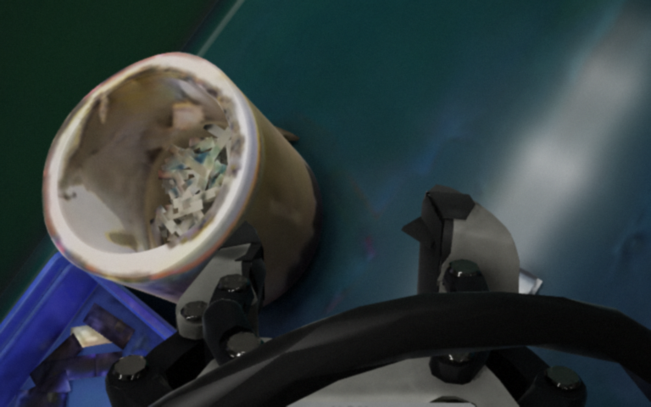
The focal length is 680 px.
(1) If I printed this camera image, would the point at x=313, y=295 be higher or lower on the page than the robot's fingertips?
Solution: lower
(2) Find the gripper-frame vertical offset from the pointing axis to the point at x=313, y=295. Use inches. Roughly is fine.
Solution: down by 3 inches
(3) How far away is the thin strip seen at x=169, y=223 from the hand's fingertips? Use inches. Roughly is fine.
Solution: about 7 inches
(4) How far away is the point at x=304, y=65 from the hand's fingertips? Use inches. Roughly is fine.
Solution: about 8 inches
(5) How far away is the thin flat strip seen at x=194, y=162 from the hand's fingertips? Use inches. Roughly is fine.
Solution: about 6 inches
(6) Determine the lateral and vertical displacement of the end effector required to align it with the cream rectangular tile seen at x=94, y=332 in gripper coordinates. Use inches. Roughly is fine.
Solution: left by 5 inches, down by 5 inches
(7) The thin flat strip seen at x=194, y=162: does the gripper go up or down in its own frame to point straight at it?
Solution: down
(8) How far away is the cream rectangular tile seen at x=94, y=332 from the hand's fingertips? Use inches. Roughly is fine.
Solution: about 8 inches
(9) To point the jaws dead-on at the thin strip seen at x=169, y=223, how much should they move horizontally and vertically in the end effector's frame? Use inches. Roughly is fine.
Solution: left by 3 inches, down by 2 inches
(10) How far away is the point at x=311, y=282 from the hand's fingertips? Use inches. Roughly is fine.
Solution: about 5 inches
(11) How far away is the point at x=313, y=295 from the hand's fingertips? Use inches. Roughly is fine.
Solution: about 5 inches
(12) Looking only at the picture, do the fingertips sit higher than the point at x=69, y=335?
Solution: yes
